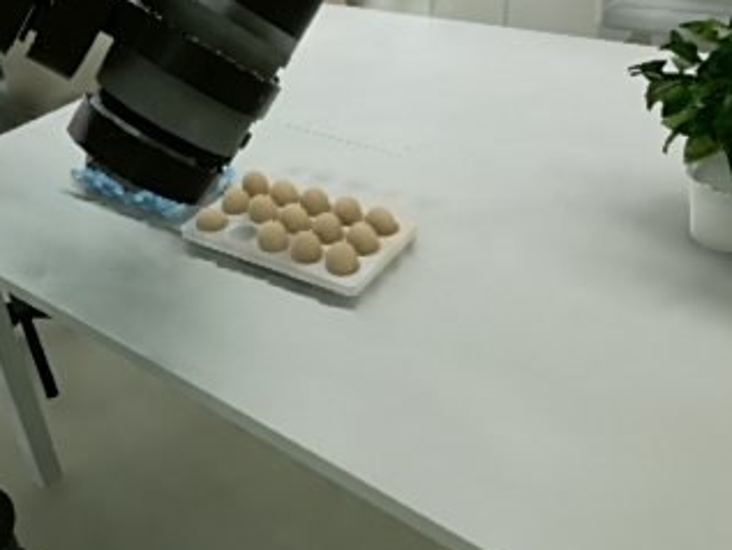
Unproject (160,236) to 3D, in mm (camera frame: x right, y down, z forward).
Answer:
(-297, -55, 1086)

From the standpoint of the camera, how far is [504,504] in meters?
0.716

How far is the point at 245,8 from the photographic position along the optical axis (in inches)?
16.04

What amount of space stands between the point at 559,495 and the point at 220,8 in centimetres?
52.7

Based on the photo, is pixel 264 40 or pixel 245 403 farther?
pixel 245 403

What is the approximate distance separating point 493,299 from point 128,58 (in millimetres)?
627

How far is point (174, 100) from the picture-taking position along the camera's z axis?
415mm

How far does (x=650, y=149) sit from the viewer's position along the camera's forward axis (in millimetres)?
1261

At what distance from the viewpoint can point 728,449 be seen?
769 millimetres

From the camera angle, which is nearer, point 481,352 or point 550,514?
point 550,514

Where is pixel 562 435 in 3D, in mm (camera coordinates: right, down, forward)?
(185, 152, 782)

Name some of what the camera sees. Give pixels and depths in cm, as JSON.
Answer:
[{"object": "white egg tray", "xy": [315, 273], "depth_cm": 95.6}]

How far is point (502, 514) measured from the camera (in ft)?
2.323

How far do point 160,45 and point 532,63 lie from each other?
1.289 metres

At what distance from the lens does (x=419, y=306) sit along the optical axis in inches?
37.29

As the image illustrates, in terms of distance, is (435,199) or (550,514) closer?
(550,514)

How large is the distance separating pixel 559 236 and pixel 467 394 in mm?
330

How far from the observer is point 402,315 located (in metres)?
0.933
